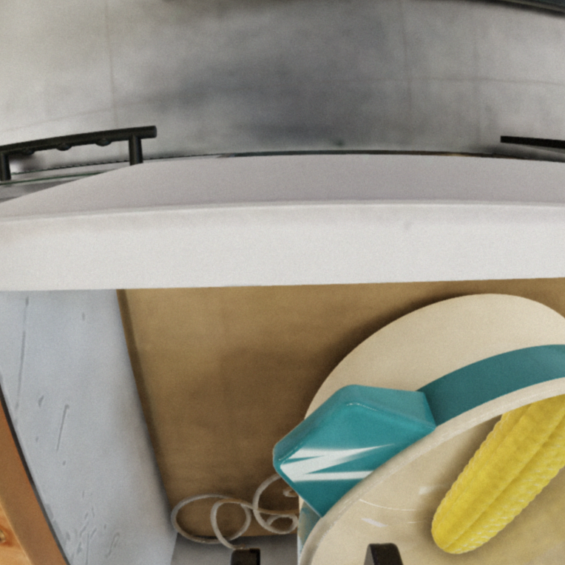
the yellow toy corn L/R of the fingertips:
Right.
the surface at (x=265, y=462) L/R of the fingertips:
Left.
the surface at (x=120, y=194) L/R of the fingertips:
Left.
